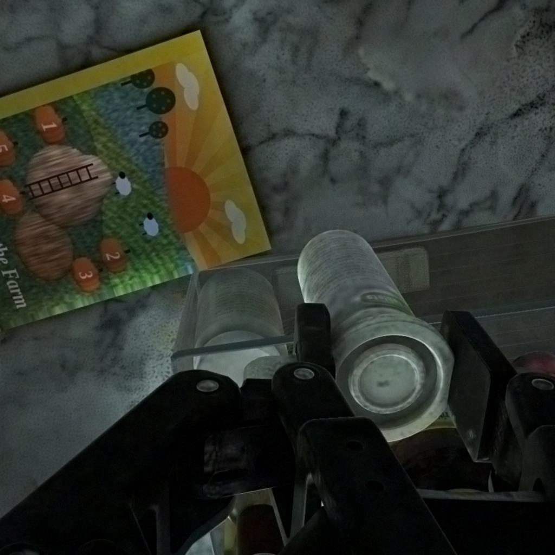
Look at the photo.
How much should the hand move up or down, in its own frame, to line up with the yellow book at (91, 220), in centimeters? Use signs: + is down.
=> 2.7
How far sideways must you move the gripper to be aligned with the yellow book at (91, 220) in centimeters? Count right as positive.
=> -13.3
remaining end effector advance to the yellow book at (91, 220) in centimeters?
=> 22.2
